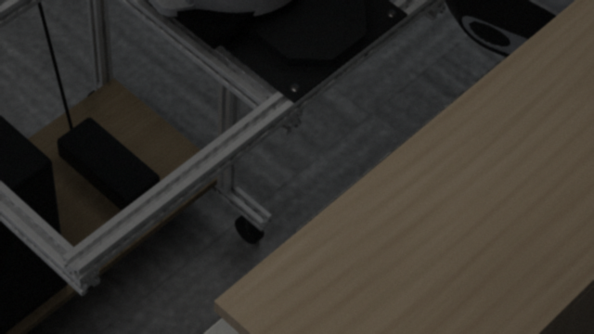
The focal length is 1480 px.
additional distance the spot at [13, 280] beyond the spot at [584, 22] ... 96.7 cm
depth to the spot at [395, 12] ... 135.6 cm
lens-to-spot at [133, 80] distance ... 216.7 cm
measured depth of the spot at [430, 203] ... 69.7 cm
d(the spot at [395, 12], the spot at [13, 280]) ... 63.3 cm
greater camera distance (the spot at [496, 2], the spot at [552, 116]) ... the spot at [496, 2]
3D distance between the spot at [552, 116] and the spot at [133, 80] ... 148.4 cm
